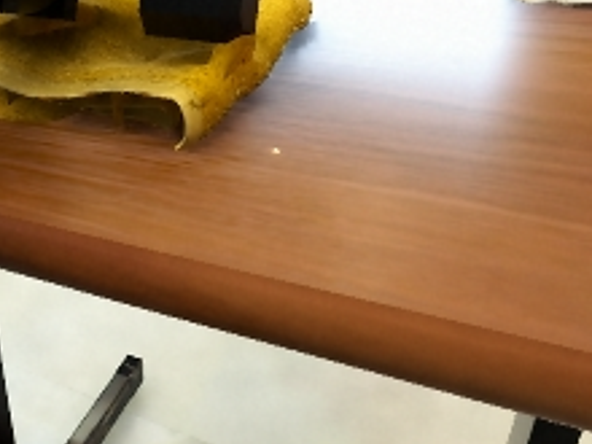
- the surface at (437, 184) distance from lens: 255 mm
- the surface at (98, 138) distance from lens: 270 mm
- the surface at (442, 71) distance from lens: 348 mm
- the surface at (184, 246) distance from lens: 213 mm
